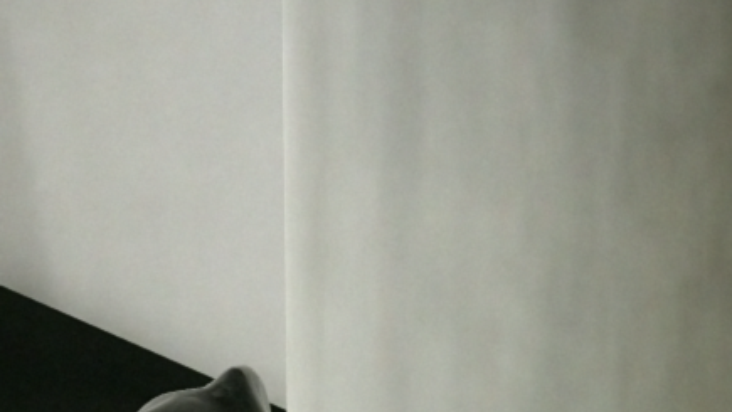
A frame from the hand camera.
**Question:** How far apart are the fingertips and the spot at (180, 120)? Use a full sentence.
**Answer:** The spot at (180, 120) sits 38.9cm from the gripper's fingertips.

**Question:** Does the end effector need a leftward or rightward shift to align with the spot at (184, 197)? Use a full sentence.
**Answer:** The side of the gripper that the spot at (184, 197) is on is the left.

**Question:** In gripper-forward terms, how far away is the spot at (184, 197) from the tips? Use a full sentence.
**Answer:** In the pointing direction, the distance still to close between the jaws and the spot at (184, 197) is 36.3cm.

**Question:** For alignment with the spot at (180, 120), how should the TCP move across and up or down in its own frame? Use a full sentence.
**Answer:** To line the gripper up with the spot at (180, 120) in its own frame, it should move 11.4cm to the left and 8.8cm down.

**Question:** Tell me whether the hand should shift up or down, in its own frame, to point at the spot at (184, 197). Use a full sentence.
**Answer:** In the gripper's frame, the vertical direction toward the spot at (184, 197) is down.

